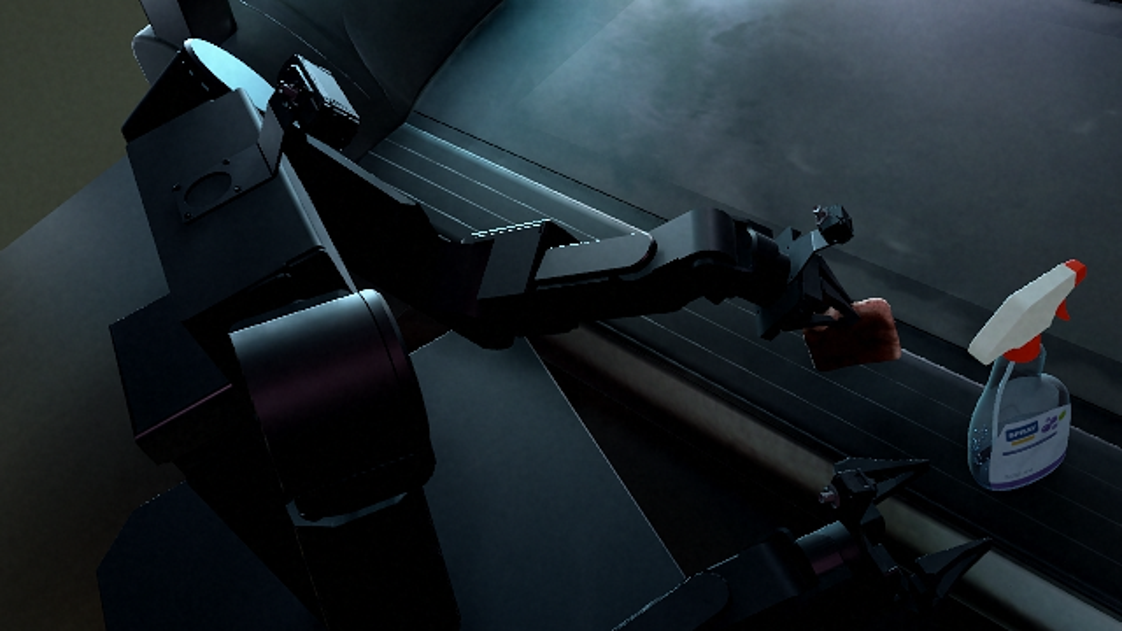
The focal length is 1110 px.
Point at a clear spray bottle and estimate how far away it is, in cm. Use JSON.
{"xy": [1017, 414], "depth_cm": 97.1}
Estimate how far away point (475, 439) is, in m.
1.34
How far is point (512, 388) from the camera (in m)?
1.38
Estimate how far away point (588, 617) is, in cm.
114.2
